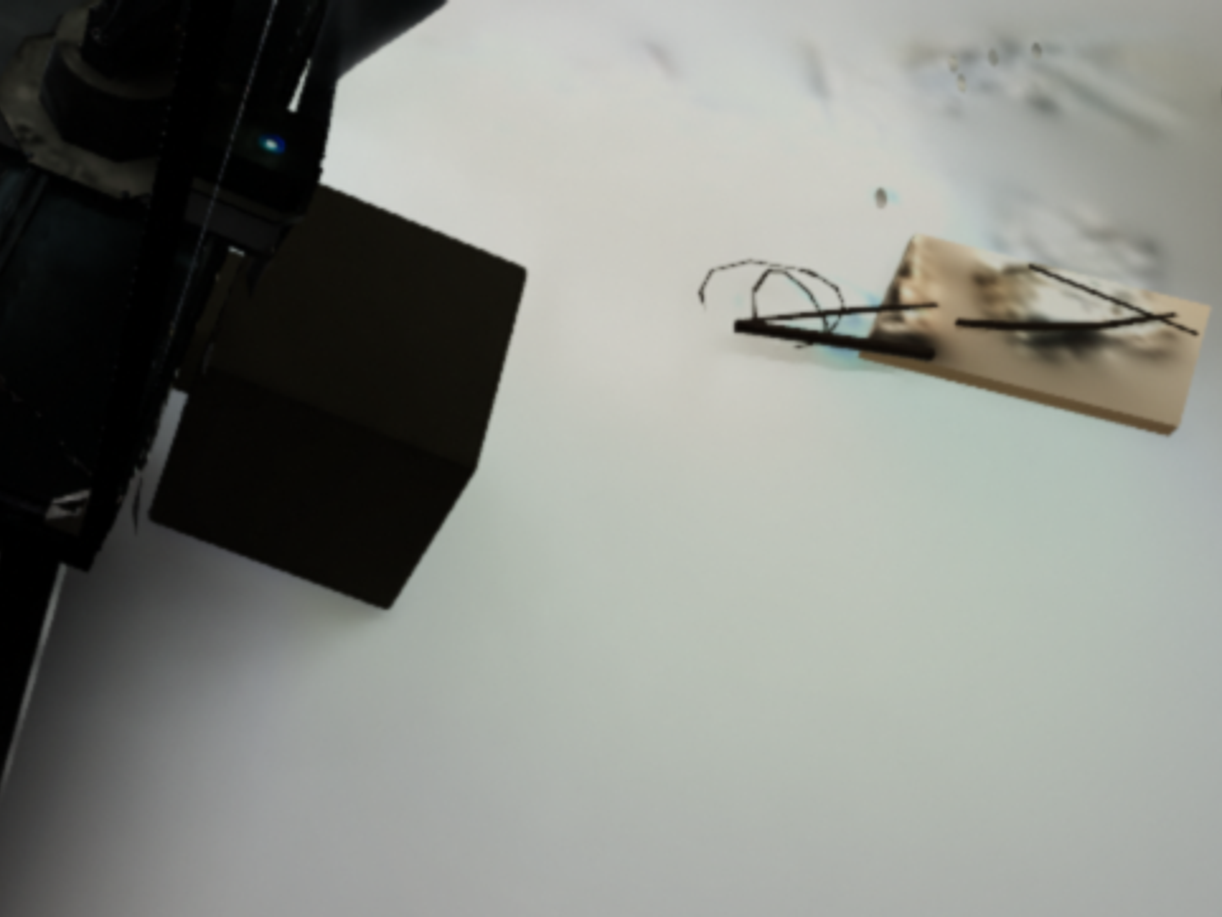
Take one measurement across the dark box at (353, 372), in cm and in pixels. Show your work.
Actual size ≈ 49.3 cm
Endpoints: (279, 569), (411, 221)
Size in pixels = √((411 − 279)² + (569 − 221)²) = 372 px
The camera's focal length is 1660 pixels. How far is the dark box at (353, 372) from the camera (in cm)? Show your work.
Depth = focal length × actual size / size in pixels = 1660 × 49.3 / 372 = 220.0 cm
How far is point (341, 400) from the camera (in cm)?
197.6
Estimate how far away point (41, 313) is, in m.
1.406
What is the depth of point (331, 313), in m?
2.042
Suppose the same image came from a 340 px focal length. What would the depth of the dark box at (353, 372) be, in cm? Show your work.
Depth = focal length × actual size / size in pixels = 340 × 49.3 / 372 = 45.1 cm
